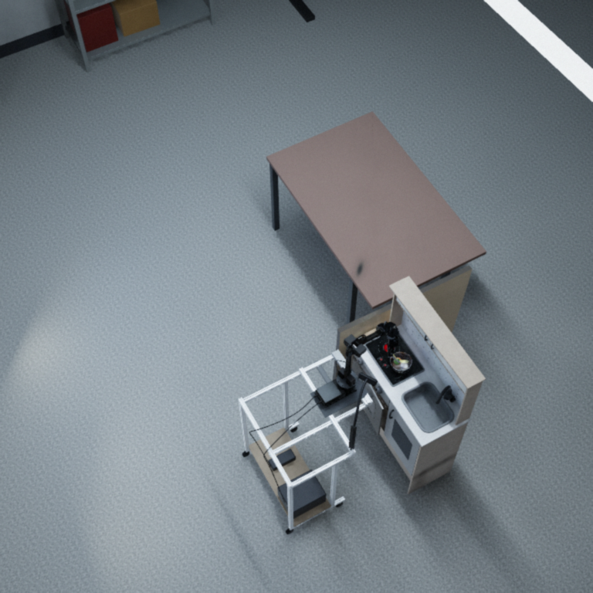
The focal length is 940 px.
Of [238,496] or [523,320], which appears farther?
[523,320]

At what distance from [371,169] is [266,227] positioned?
3.041 feet

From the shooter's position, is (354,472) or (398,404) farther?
(354,472)

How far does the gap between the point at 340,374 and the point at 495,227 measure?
1978mm

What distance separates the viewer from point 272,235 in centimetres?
593.5

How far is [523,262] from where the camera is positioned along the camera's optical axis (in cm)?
581.4

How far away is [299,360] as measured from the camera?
17.896ft

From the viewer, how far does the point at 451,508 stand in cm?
497.5

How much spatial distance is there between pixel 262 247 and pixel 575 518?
243.8cm

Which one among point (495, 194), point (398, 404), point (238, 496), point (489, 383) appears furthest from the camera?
point (495, 194)

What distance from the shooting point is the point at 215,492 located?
16.497 ft

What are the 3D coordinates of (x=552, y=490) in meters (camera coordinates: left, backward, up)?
(-1.376, -5.025, -1.044)

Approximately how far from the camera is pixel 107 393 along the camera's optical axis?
17.537ft

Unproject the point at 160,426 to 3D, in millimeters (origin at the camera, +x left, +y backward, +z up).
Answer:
(763, -5234, -728)

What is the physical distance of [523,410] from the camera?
17.317 feet

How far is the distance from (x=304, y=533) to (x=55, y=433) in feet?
4.91

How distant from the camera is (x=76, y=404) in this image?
17.420 feet
